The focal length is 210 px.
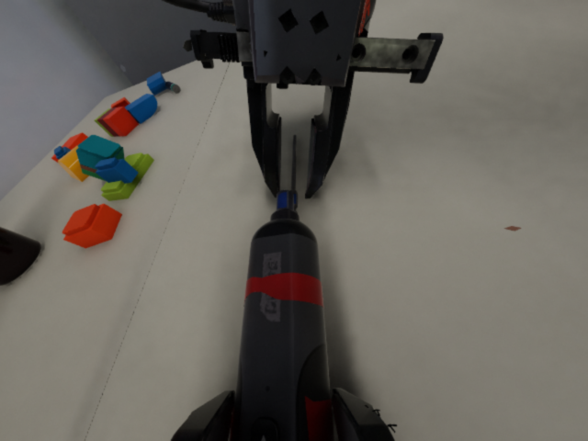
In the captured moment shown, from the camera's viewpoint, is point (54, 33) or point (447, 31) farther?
point (54, 33)

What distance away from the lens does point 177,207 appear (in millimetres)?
191

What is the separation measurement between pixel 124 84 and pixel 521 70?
879 millimetres

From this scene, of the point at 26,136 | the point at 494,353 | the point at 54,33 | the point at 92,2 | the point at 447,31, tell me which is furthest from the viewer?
the point at 54,33

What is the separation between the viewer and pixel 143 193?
220 mm

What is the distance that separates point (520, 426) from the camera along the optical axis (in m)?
0.073

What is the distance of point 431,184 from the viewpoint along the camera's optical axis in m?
0.133

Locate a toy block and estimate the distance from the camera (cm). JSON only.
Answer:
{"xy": [120, 173], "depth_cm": 21.2}

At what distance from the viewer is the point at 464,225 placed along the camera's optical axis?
114 millimetres

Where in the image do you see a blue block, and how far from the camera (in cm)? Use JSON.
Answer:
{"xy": [142, 111], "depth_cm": 33.6}

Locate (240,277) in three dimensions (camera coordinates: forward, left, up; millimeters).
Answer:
(132, 36, -38)

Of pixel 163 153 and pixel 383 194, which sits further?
pixel 163 153

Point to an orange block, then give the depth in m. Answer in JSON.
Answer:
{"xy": [105, 220], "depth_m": 0.190}

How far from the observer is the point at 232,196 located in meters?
0.178

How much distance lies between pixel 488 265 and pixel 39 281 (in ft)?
1.135

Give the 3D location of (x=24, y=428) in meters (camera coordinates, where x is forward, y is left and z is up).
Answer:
(0.115, 0.160, -0.123)

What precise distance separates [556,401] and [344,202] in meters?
0.116

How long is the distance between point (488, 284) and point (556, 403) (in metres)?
0.041

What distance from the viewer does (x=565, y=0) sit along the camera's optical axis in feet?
0.663

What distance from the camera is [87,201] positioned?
0.246m
